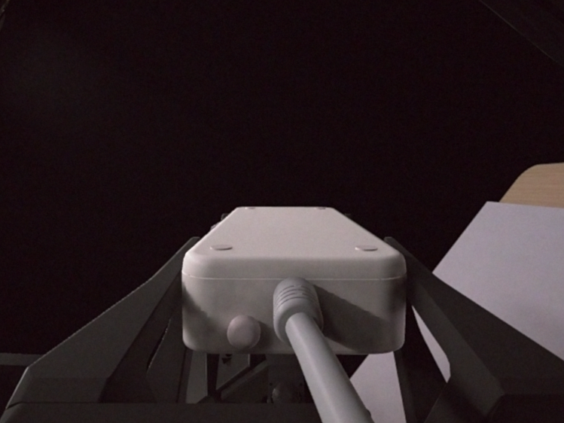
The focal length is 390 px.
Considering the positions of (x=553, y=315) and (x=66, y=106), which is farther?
(x=66, y=106)

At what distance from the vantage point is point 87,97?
1400mm

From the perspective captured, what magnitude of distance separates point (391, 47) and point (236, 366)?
137.7 centimetres

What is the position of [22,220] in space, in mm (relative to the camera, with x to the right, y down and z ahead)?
(-936, 34, 1422)

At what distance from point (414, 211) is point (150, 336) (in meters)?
1.575

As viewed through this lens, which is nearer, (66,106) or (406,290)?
(406,290)

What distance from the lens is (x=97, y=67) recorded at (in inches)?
53.67

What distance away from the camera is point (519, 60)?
4.945 feet

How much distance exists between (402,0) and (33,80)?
1.341 m

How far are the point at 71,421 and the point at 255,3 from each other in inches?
60.41

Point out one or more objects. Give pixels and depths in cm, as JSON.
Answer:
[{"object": "white power strip", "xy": [314, 249], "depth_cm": 12.4}, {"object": "grey power cord", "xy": [336, 390], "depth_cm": 6.1}]

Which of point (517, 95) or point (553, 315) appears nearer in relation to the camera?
point (553, 315)

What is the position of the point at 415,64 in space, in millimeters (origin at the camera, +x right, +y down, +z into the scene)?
(507, -559, 1496)

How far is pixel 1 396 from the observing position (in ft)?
1.421

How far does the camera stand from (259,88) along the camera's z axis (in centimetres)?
143.2

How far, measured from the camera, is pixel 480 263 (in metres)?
0.650

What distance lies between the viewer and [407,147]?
1.526m

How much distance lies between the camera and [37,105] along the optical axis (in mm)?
1377
